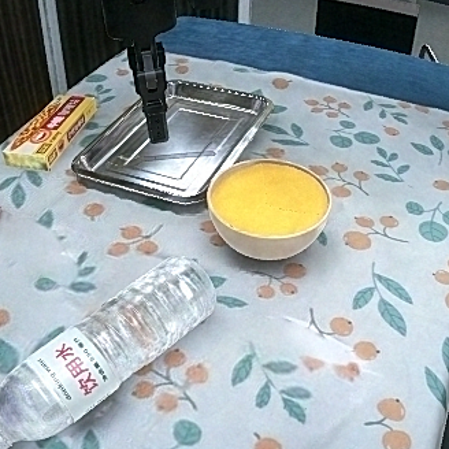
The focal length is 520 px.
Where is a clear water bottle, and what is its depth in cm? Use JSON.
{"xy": [33, 408], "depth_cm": 32.6}
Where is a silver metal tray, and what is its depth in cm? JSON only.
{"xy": [207, 112], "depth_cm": 69.3}
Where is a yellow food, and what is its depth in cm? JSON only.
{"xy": [227, 204], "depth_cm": 48.8}
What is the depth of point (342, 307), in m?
0.458
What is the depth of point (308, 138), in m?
0.654
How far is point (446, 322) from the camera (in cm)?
44.4
